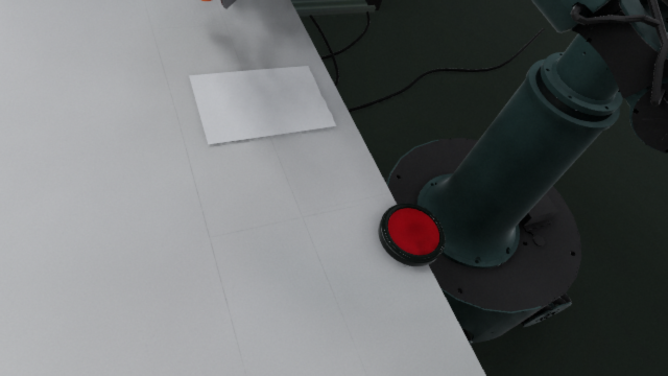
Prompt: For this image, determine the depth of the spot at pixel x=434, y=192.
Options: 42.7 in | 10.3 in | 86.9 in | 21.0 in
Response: 42.7 in

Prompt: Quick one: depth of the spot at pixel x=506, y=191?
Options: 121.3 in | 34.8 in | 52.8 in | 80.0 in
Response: 34.8 in

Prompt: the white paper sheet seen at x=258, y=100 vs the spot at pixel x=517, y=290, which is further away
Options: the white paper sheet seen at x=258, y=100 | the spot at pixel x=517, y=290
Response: the spot at pixel x=517, y=290

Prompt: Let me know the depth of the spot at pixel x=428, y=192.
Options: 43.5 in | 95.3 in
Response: 43.5 in

